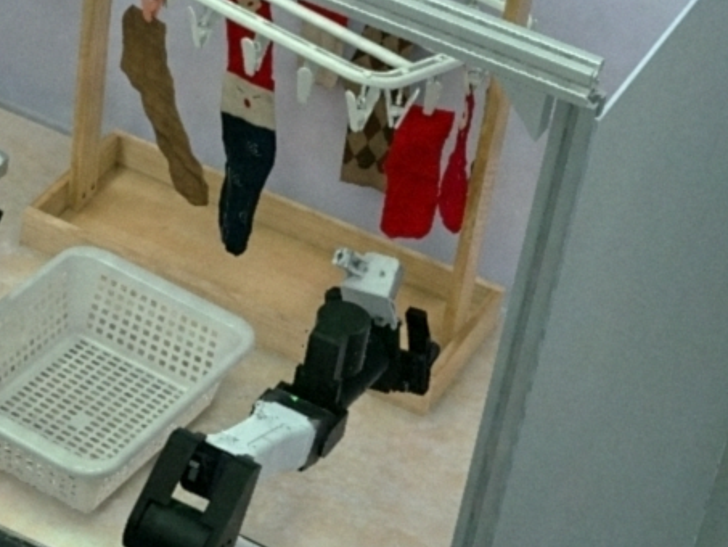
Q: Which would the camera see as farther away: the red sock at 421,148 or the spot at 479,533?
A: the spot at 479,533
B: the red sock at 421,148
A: B
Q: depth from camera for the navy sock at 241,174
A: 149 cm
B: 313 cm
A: B
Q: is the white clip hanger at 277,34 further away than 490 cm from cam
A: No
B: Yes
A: A
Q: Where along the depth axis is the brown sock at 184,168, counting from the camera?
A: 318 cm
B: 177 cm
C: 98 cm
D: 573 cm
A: A
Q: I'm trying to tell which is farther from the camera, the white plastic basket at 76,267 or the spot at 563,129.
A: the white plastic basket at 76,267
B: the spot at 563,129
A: A
